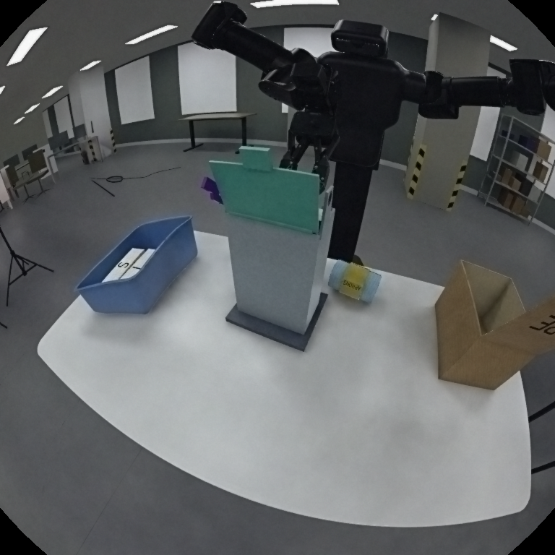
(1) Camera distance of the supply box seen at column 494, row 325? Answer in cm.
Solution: Roughly 43.9 centimetres
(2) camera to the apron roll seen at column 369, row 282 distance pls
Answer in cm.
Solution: Roughly 51.7 centimetres
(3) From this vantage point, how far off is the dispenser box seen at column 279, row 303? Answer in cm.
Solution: Roughly 44.8 centimetres
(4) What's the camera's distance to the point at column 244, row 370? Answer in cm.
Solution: Roughly 43.3 centimetres
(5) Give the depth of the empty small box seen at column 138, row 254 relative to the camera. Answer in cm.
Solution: Roughly 57.2 centimetres
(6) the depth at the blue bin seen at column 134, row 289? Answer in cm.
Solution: Roughly 46.3 centimetres
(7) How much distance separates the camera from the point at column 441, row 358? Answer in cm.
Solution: Roughly 42.3 centimetres
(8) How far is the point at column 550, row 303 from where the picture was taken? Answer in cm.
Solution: Roughly 16.0 centimetres
